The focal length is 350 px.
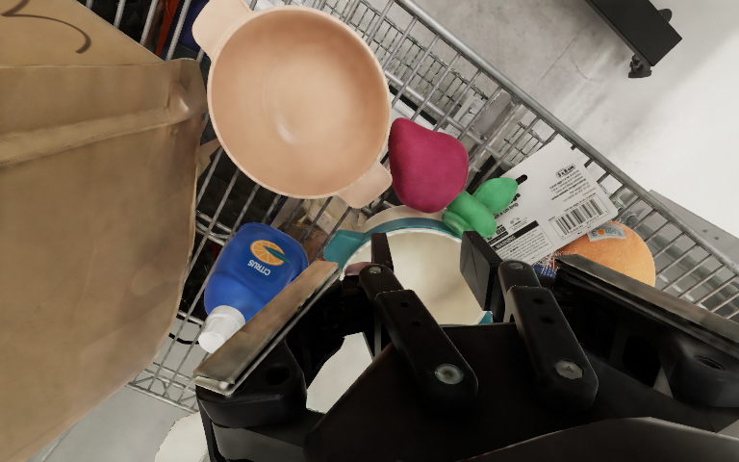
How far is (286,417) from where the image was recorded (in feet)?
0.253

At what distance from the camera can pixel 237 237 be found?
29.4 centimetres

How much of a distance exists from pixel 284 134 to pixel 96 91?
0.130 meters

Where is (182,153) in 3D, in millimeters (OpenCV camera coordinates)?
(-146, -61, 275)

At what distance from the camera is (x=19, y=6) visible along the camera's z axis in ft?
0.646

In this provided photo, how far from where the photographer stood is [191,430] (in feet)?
0.785

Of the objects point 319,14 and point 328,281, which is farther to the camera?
point 319,14

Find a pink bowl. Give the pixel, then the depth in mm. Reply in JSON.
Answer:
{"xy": [280, 103], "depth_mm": 275}

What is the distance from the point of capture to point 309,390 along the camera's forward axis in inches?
9.87

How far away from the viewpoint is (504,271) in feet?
0.405

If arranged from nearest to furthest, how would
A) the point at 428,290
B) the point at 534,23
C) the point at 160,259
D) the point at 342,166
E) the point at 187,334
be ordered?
the point at 342,166 < the point at 160,259 < the point at 428,290 < the point at 534,23 < the point at 187,334

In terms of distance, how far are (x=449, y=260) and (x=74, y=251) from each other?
0.929 feet

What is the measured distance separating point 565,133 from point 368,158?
0.155 meters

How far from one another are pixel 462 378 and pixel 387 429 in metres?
0.018

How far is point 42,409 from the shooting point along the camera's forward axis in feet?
0.922

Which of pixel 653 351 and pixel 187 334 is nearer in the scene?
pixel 653 351

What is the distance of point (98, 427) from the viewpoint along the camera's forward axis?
2.864 feet

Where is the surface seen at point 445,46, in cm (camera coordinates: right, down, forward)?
(19.3, -47.1, 89.8)
